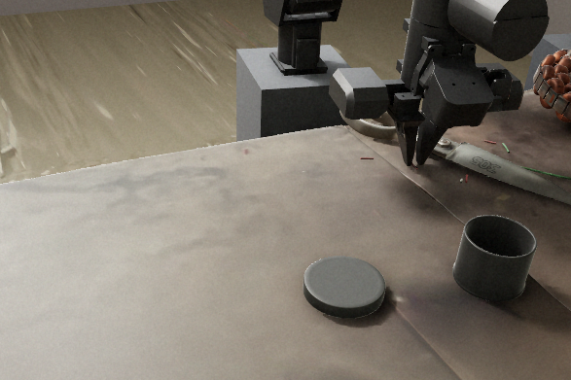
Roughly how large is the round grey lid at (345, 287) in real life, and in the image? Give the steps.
True size ≈ 6.3 cm
Edge pixels: (303, 281), (385, 293)
Size in pixels = √((385 - 303)² + (293 - 281)²) = 83 px
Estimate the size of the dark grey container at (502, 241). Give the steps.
True size ≈ 7.2 cm
Edge pixels: (482, 299), (506, 217)
Size in pixels = √((506 - 482)² + (299 - 217)²) = 85 px
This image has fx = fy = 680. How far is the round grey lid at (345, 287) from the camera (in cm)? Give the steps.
Distance from the camera = focal length · true size / size in pixels = 680 · 6.3 / 83 = 51.6 cm
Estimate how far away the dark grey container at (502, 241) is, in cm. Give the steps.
Distance from the camera = focal length · true size / size in pixels = 680 · 7.2 / 85 = 57.6 cm
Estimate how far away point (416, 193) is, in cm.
66.7
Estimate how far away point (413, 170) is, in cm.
71.1
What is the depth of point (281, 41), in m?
0.891
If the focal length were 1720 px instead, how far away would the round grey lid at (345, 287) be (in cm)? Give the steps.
Distance from the camera = focal length · true size / size in pixels = 1720 · 6.3 / 83 = 130.6 cm
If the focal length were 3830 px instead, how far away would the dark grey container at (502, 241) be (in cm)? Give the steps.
Distance from the camera = focal length · true size / size in pixels = 3830 · 7.2 / 85 = 324.4 cm
